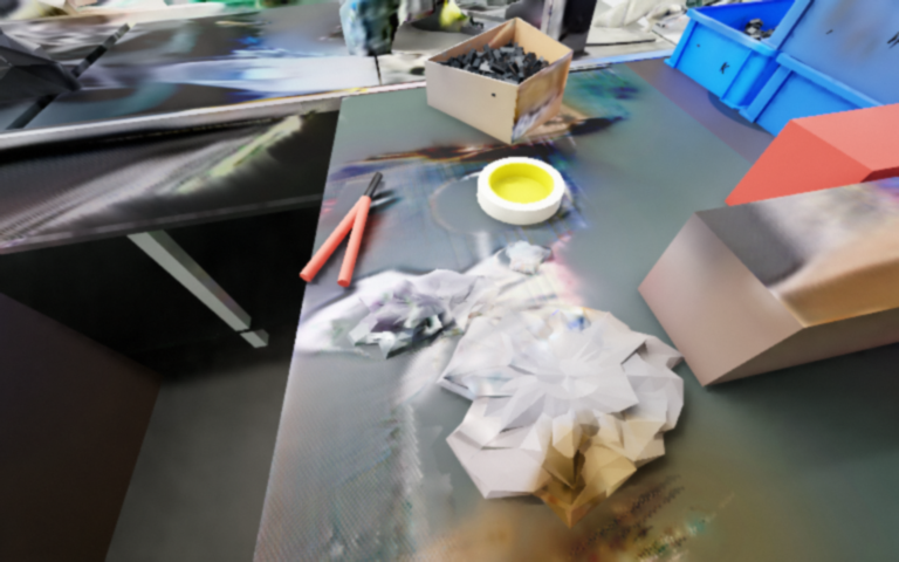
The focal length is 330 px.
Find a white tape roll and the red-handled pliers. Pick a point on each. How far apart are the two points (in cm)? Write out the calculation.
White tape roll: pixel (517, 197), depth ≈ 39.4 cm
Red-handled pliers: pixel (345, 274), depth ≈ 31.9 cm
Offset in the image plane ≈ 20.3 cm
Depth offset = 39.4 - 31.9 = 7.5 cm
Distance = sqrt(offset in the image plane^2 + depth offset^2) = sqrt(20.3^2 + 7.5^2) = 21.6 cm
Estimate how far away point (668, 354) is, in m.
0.266
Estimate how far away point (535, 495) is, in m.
0.214
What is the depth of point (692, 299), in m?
0.252
